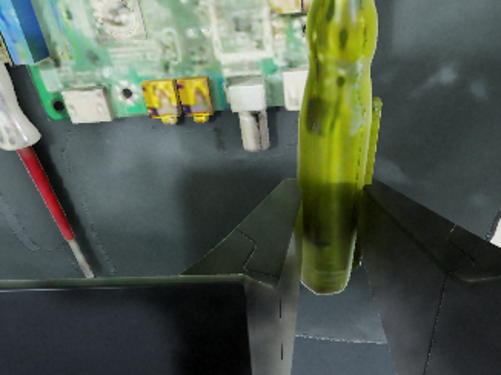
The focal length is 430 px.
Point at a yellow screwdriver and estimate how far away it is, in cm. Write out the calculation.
Pixel: (349, 140)
Edge pixels: (303, 95), (380, 102)
Size in pixels = sqrt((380 - 303)^2 + (102 - 95)^2) = 77 px
Real size: about 1.7 cm
Depth = focal length * real size / size in pixels = 430 * 1.7 / 77 = 9.5 cm
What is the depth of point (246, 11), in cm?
14.0
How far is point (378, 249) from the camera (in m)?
0.091
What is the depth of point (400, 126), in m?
0.166
